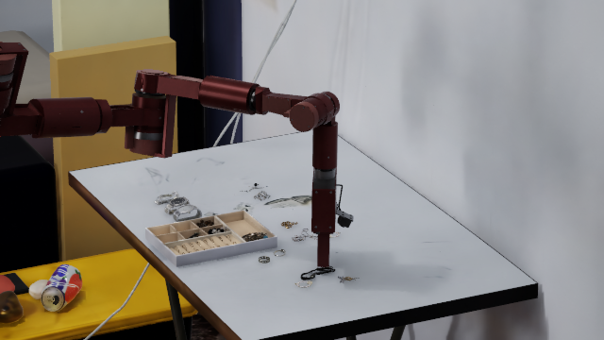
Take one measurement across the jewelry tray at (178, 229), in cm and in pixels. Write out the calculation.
True size ≈ 22.5 cm
Edge pixels: (155, 248), (266, 228)
Size in the image = √((266 - 155)² + (248 - 228)²) = 113 px
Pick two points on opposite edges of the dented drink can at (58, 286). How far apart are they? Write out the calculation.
True size ≈ 7.0 cm
Edge pixels: (49, 280), (74, 297)
Size in the image = √((74 - 49)² + (297 - 280)²) = 30 px
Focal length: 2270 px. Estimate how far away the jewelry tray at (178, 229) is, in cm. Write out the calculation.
Depth = focal length · true size / size in the image = 2270 · 22.5 / 113 = 452.0 cm
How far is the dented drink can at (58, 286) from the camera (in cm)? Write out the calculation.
Depth = focal length · true size / size in the image = 2270 · 7.0 / 30 = 529.7 cm
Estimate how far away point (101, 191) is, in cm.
468.1
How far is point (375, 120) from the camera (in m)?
4.827
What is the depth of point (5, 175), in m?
5.333
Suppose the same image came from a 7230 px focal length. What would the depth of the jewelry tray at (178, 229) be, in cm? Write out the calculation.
Depth = focal length · true size / size in the image = 7230 · 22.5 / 113 = 1439.6 cm
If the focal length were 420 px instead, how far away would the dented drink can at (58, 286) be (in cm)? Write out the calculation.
Depth = focal length · true size / size in the image = 420 · 7.0 / 30 = 98.0 cm
